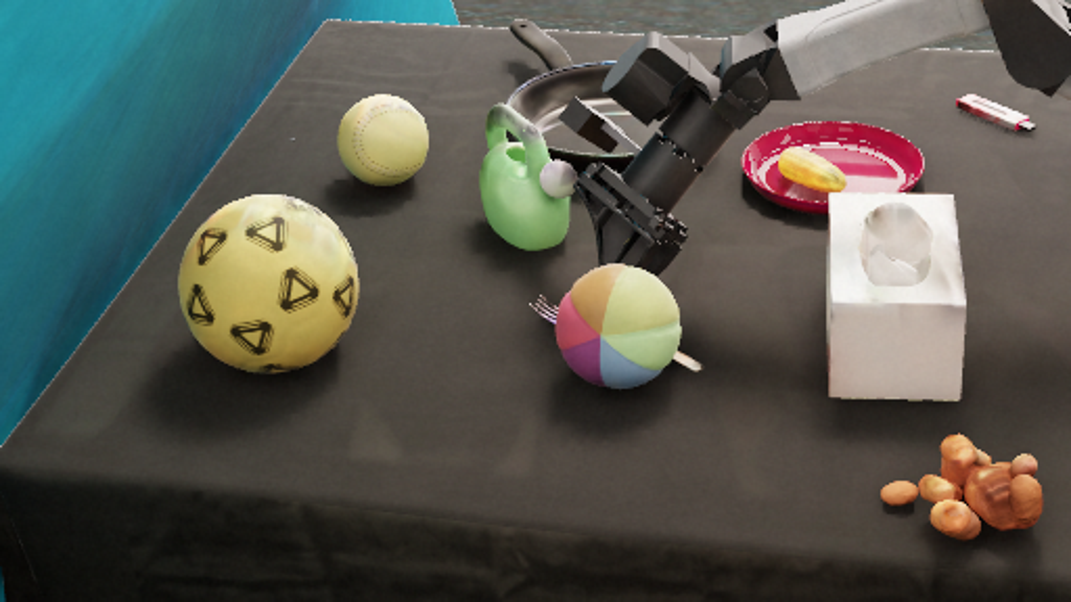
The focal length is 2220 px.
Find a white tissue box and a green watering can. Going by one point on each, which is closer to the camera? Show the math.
White tissue box: pixel (921, 345), depth: about 190.7 cm
Green watering can: pixel (532, 178), depth: about 215.2 cm
Compare the depths: 190.7 < 215.2
Closer to the camera: white tissue box
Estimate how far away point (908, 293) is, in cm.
190.2
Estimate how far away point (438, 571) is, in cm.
184.6
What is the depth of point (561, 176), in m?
2.12
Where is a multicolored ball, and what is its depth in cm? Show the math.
Location: (622, 314)
Edges: (573, 371), (662, 282)
Size in pixels = sqrt((662 - 573)^2 + (371 - 282)^2) = 126 px
Physical size: about 11.1 cm
Distance = focal length * physical size / size in pixels = 2220 * 11.1 / 126 = 195.6 cm
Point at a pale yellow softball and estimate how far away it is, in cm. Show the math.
Location: (385, 157)
Edges: (351, 108), (416, 173)
Size in pixels = sqrt((416 - 351)^2 + (173 - 108)^2) = 92 px
Physical size: about 9.4 cm
Distance = focal length * physical size / size in pixels = 2220 * 9.4 / 92 = 226.8 cm
